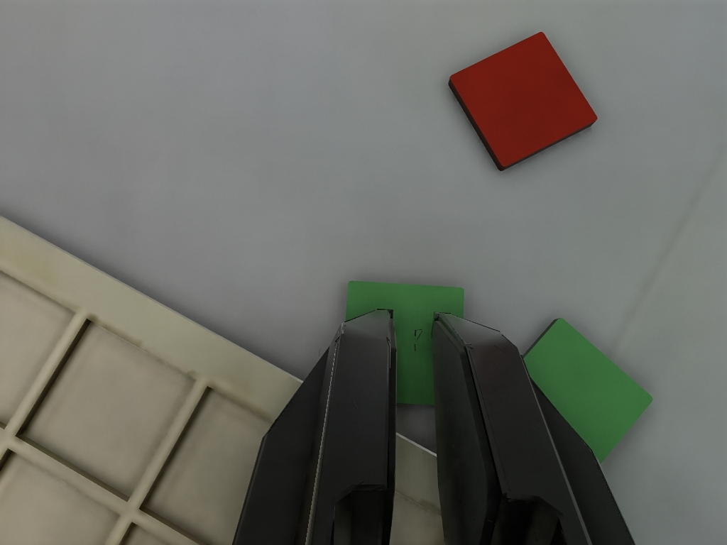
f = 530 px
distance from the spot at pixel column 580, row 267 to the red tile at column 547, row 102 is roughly 0.038 m
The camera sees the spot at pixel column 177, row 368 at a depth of 0.108 m.
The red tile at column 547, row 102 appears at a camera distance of 0.120 m.
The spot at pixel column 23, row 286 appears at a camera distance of 0.114 m.
